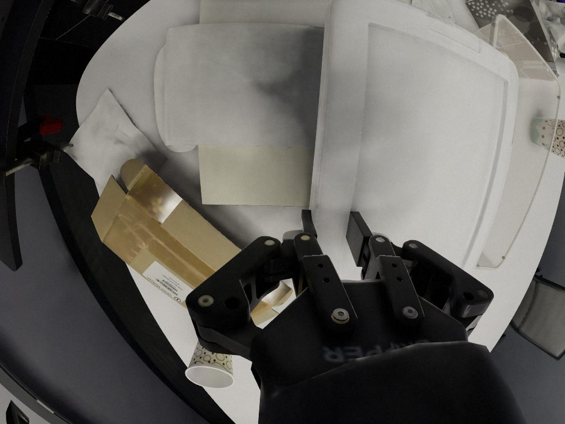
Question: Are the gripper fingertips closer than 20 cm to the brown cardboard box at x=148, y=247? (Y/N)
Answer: N.

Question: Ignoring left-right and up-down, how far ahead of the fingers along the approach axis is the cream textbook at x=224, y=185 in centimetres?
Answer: ~11.6 cm.

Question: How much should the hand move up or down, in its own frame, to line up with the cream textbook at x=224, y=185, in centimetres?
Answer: Down by 1.2 cm.

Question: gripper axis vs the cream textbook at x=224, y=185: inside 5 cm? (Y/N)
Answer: N.

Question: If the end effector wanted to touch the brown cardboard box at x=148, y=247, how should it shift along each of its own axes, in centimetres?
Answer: Left by 21.3 cm, down by 8.7 cm, forward by 8.9 cm.

